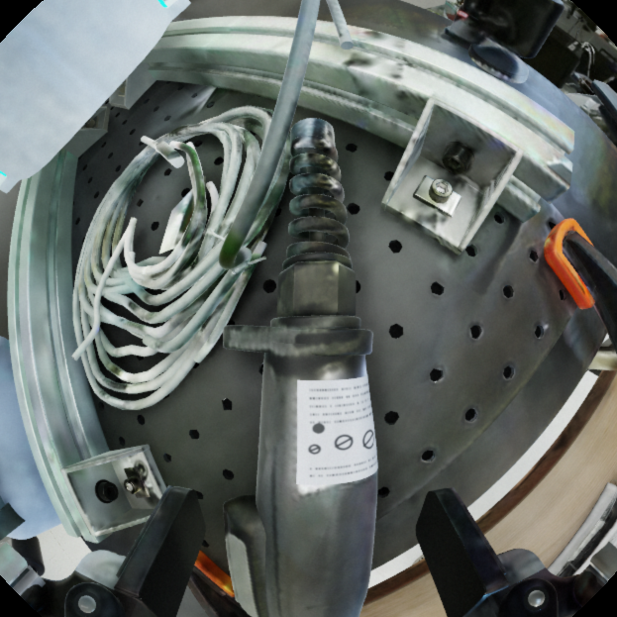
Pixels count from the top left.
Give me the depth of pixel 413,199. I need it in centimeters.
10.6 cm
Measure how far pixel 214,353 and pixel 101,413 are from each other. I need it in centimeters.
9.4 cm
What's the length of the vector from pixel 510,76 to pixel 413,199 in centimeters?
16.7 cm
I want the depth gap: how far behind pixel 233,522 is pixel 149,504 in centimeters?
3.4 cm
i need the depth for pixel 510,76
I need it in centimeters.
11.8 cm
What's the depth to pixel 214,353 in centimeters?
12.1 cm
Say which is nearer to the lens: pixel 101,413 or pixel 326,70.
pixel 326,70
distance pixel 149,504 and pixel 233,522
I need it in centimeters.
7.8 cm
